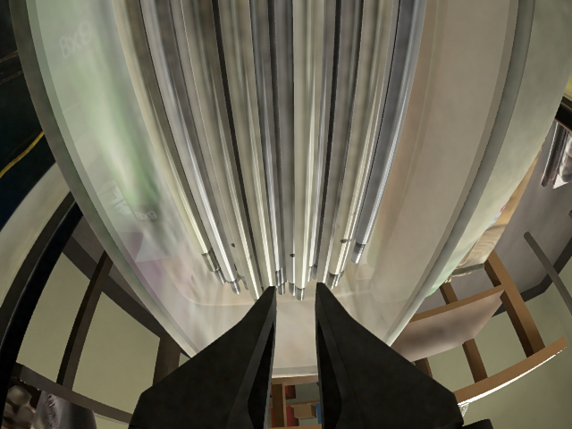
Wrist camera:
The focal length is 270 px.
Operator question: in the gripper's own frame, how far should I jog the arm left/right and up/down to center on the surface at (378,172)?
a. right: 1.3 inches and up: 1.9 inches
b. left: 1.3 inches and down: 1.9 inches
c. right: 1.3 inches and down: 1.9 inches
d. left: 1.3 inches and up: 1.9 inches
a.
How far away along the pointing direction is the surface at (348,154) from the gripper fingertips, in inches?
0.3 inches
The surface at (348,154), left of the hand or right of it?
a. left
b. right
b.
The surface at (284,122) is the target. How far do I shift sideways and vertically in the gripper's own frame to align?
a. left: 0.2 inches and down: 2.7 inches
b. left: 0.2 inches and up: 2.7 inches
b.
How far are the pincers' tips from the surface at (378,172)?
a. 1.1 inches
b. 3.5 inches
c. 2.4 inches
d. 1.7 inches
c.
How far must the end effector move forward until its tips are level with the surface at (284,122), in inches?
0.2 inches
